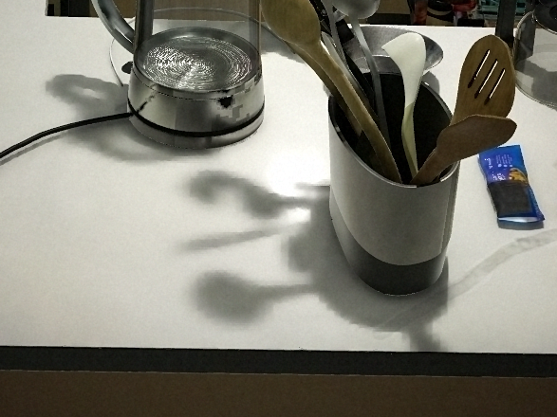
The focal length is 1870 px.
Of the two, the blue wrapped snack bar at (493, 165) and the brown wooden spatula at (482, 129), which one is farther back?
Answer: blue wrapped snack bar
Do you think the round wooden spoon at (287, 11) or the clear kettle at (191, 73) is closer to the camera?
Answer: round wooden spoon
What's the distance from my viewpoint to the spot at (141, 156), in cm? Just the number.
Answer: 206
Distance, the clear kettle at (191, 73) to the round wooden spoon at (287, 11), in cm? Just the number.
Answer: 29
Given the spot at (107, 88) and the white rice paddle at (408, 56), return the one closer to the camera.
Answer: white rice paddle at (408, 56)
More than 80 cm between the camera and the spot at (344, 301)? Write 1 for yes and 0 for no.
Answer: 1
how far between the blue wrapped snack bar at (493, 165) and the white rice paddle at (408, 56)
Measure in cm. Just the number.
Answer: 23
